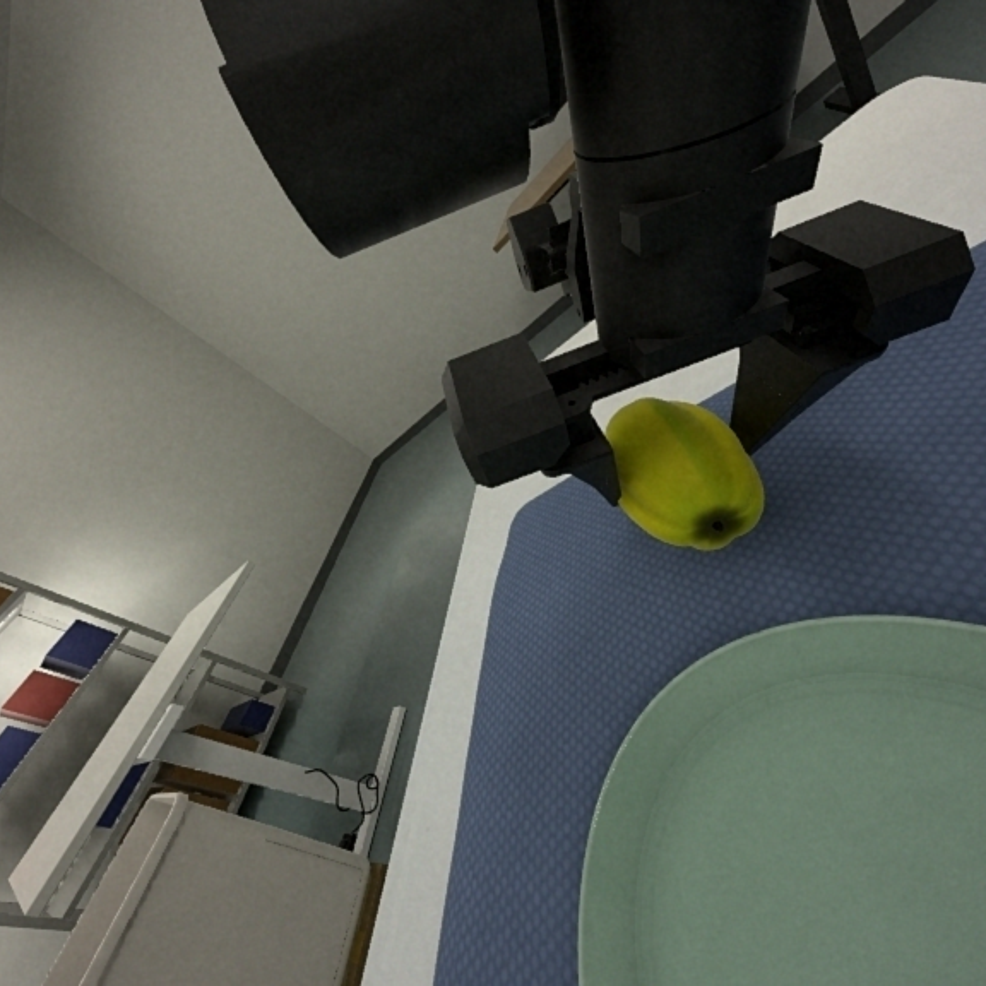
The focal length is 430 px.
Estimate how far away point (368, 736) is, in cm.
178.8
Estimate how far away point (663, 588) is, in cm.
24.4
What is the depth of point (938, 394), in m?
0.198
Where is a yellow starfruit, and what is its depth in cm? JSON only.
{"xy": [668, 483], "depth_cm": 18.7}
